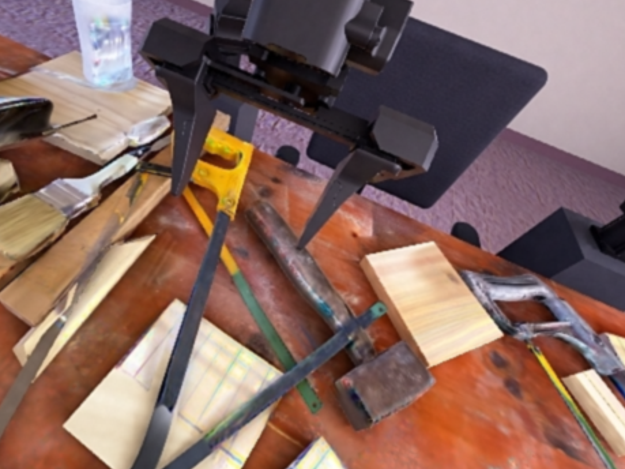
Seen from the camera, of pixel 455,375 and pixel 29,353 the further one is pixel 455,375.
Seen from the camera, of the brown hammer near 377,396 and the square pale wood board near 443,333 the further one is the square pale wood board.
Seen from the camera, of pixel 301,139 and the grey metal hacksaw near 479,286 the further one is pixel 301,139.
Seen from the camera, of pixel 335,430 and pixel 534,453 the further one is pixel 534,453.
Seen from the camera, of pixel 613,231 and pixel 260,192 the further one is pixel 613,231.
